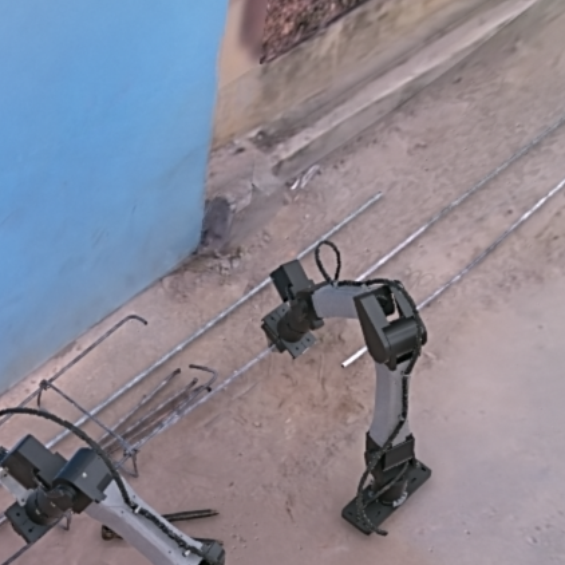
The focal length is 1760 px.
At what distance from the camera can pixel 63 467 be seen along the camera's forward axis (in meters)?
2.612

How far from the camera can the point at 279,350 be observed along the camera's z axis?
3429mm

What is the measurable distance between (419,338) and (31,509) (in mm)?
742

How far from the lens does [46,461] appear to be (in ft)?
8.666

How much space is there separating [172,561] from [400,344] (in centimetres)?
65.2

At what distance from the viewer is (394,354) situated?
10.019ft

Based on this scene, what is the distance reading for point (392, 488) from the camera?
3250mm

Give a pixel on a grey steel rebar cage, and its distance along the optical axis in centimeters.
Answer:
[130, 449], 322.6 centimeters

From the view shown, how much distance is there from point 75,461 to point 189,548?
210mm

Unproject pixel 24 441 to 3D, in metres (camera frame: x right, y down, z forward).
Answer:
(-0.381, 0.234, 2.640)

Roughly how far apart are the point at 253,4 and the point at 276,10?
0.288 ft

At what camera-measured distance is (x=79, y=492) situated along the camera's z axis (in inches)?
101.86

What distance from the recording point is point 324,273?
322.1 centimetres

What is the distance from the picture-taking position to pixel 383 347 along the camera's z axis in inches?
119.67

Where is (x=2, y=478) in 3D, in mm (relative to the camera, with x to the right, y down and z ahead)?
(-431, 301, 2750)
